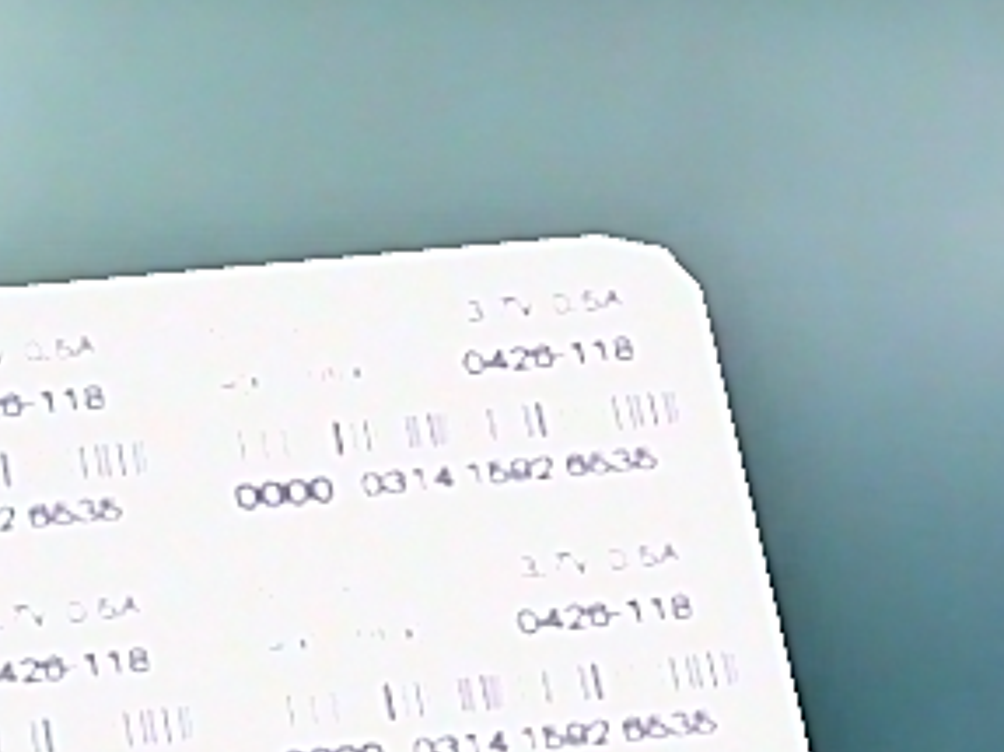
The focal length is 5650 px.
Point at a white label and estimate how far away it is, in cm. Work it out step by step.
Pixel: (481, 613)
Edge pixels: (238, 678), (755, 625)
Apparent size = √((755 - 238)² + (678 - 625)²) = 520 px
Actual size ≈ 4.5 cm
Depth = focal length × actual size / apparent size = 5650 × 4.5 / 520 = 48.9 cm
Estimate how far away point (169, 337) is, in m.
0.495
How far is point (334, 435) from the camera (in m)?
0.491
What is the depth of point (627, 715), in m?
0.479
